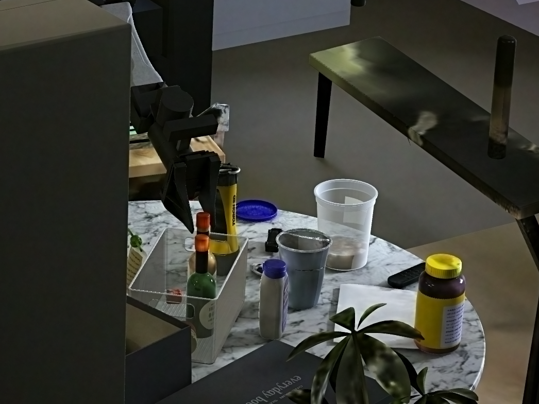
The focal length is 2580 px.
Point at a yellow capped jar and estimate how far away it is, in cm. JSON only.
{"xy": [438, 303], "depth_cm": 434.7}
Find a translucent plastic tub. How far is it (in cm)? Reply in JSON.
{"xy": [343, 216], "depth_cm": 461.8}
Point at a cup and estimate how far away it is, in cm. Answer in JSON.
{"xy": [301, 271], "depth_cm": 448.0}
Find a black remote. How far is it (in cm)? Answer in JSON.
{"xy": [401, 282], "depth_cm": 460.4}
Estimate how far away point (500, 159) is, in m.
5.99
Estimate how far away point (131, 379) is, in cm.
409.9
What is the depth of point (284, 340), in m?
4.41
